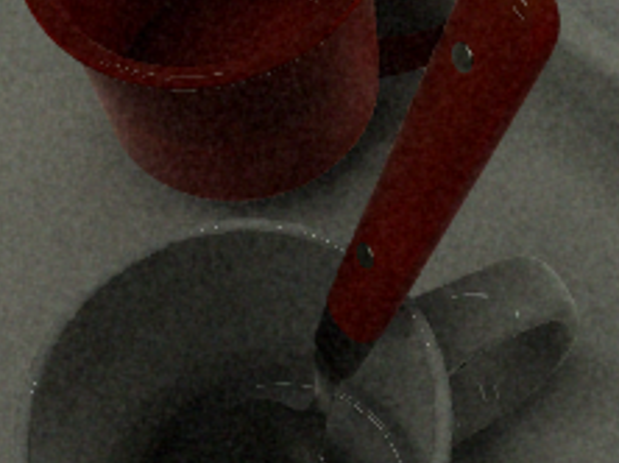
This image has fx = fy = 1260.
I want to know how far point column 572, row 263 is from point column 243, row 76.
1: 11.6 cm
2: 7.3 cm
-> 1
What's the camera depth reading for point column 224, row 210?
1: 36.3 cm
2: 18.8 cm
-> 1
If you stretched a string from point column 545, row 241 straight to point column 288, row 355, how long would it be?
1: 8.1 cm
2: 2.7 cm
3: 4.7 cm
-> 1
